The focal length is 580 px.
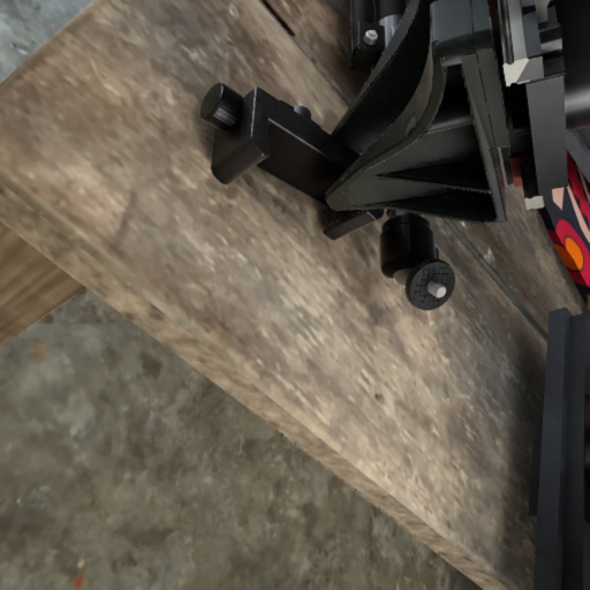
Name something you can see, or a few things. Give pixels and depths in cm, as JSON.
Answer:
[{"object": "black phone clamp", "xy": [256, 131], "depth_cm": 23.7}, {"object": "black tripod", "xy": [418, 250], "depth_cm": 28.6}]

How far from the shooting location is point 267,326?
0.25 m

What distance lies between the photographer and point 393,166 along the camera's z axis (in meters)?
0.24

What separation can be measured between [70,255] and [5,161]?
37 mm

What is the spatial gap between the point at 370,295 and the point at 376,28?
0.17 metres

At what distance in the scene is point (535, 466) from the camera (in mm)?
366

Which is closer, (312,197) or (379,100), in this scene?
(379,100)

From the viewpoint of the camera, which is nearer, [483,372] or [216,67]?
[216,67]

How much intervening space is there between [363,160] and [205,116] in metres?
0.07

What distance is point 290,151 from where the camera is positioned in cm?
26.4

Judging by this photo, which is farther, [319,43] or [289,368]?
[319,43]

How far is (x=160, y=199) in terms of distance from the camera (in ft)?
0.75

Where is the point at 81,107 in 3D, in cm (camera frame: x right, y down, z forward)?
(-7.9, -7.0, 21.6)

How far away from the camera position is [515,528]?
347 millimetres

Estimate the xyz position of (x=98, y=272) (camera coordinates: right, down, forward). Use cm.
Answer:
(-7.1, -0.8, 21.1)

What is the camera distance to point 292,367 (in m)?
0.26

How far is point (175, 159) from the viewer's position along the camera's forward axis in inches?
9.49

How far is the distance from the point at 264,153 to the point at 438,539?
0.711 ft
